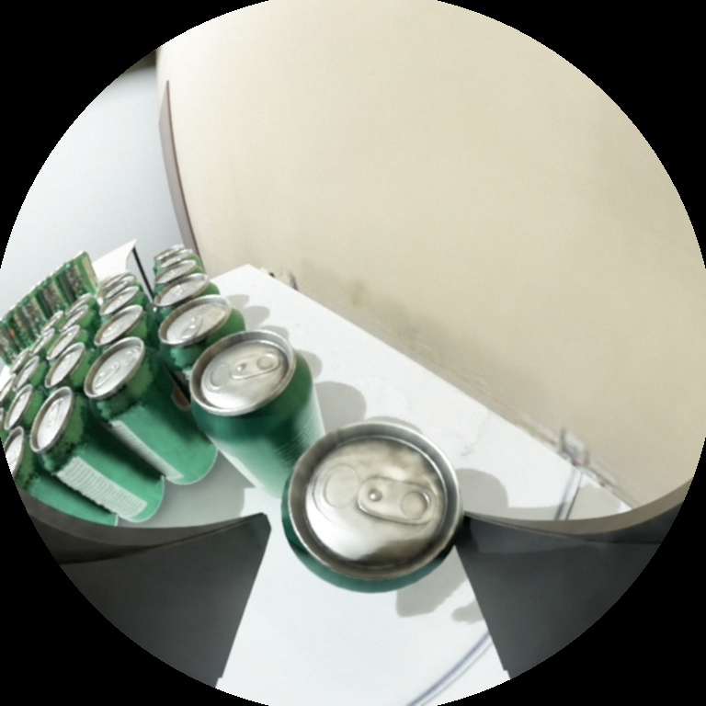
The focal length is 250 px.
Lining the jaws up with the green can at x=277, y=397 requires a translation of 3.5 cm to the left and 4.3 cm up.
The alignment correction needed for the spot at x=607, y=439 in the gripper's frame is 28.5 cm to the right and 5.2 cm down.
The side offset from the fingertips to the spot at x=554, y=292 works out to 18.0 cm to the right.
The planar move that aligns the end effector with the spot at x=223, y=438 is 5.9 cm to the left and 2.7 cm up.
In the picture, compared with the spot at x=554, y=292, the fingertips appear lower.
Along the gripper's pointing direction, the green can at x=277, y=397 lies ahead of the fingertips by 3.1 cm.
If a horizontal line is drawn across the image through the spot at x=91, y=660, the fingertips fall above it.
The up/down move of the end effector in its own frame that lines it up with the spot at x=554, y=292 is 9.4 cm up.
